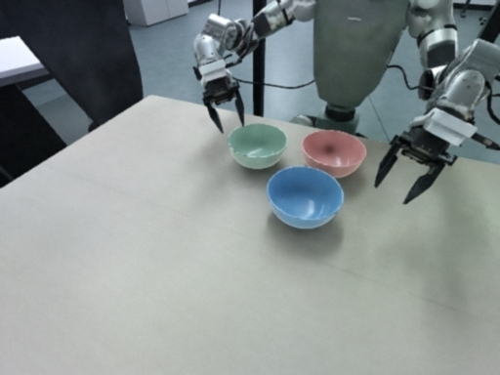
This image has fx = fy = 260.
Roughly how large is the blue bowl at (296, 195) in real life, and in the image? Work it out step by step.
Real size: about 13.0 cm
Opposite edges: (268, 197), (343, 197)
Apparent size = 343 - 268 = 75 px
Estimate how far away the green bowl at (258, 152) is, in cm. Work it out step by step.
Real size: about 13.0 cm
Opposite edges: (228, 145), (286, 145)
Apparent size = 286 - 228 = 58 px
Depth = focal length * real size / apparent size = 260 * 13.0 / 58 = 58.3 cm
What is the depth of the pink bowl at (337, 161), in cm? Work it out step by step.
Real size: about 13.3 cm
Opposite edges: (303, 139), (360, 164)
Apparent size = sqrt((360 - 303)^2 + (164 - 139)^2) = 62 px
Depth = focal length * real size / apparent size = 260 * 13.3 / 62 = 55.8 cm
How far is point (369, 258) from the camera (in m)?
0.419
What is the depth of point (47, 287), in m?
0.390
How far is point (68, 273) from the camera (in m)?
0.406
